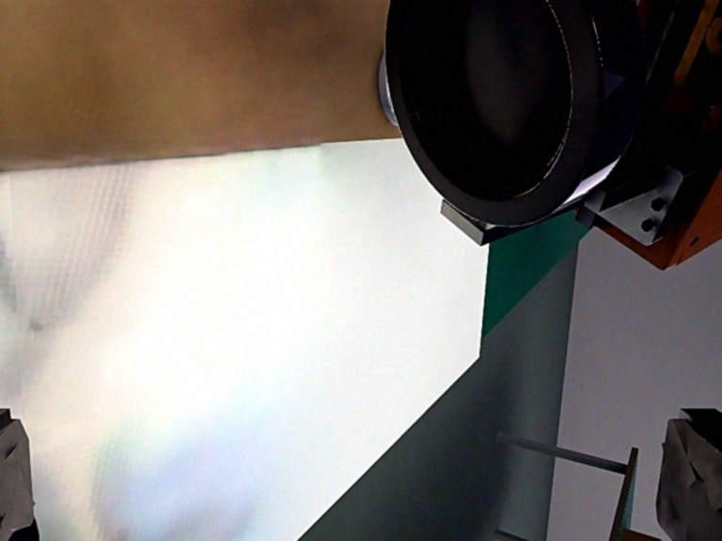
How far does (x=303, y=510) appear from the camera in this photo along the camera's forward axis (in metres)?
0.31

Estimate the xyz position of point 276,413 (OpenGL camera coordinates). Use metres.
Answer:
(-0.042, -0.071, -0.284)

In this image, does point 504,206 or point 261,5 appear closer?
point 504,206

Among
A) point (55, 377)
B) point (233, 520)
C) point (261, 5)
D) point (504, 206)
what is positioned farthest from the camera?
point (233, 520)

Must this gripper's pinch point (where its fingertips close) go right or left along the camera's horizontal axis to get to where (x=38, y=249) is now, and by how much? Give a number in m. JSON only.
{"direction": "left", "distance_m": 0.096}

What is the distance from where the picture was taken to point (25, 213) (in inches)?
6.63

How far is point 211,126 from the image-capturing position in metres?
0.23

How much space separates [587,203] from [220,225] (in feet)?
0.47

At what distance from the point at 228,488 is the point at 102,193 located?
0.15 m

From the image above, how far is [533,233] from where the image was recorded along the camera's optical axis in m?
0.68

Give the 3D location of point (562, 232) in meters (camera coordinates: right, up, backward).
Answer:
(0.291, 0.055, -0.821)

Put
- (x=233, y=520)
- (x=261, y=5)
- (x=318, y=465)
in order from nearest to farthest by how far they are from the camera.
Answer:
(x=261, y=5), (x=233, y=520), (x=318, y=465)

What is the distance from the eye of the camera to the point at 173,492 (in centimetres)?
23.0

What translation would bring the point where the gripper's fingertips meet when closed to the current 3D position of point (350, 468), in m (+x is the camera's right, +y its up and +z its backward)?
(-0.005, -0.097, -0.281)

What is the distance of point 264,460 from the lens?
0.28m

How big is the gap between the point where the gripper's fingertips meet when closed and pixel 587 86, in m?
0.07

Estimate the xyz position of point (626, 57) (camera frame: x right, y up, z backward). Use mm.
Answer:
(45, 36, -97)

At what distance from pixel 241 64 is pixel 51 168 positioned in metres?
0.09

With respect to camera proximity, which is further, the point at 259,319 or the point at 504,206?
the point at 259,319

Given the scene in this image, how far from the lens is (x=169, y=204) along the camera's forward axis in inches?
8.39

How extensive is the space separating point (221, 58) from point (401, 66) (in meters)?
0.11

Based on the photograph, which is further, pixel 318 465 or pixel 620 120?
pixel 318 465

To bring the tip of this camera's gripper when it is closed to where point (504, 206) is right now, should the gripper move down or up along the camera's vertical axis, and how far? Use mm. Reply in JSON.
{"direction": "up", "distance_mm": 40}

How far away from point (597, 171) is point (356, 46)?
230mm

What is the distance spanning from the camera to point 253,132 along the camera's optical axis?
247 mm

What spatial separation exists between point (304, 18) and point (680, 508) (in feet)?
0.84

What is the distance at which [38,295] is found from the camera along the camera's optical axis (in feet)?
0.57
